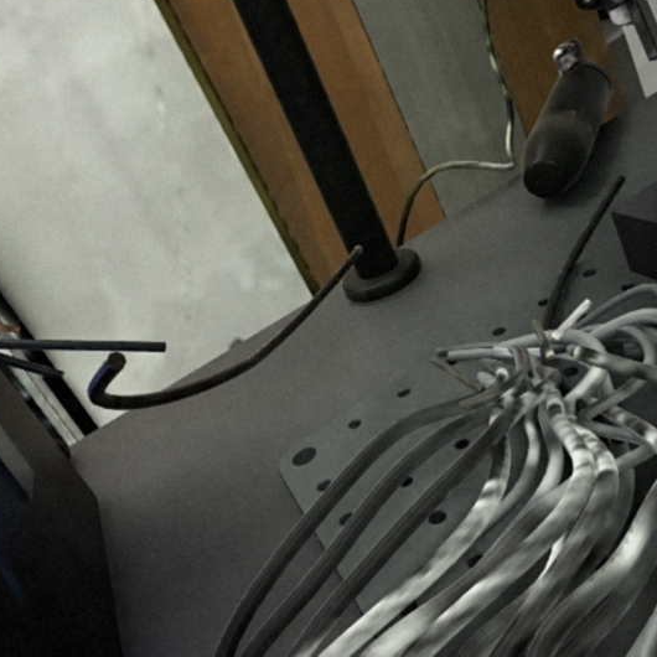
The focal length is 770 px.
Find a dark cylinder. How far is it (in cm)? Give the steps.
Position in the image: (578, 123)
Edge pixels: (540, 112), (598, 130)
Apparent size = sqrt((598 - 540)^2 + (130 - 112)^2) = 61 px
True size: about 3.8 cm
Distance = focal length * true size / apparent size = 770 * 3.8 / 61 = 48.0 cm
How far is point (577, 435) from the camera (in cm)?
21.7
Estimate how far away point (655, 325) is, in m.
0.274
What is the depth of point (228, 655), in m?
0.220
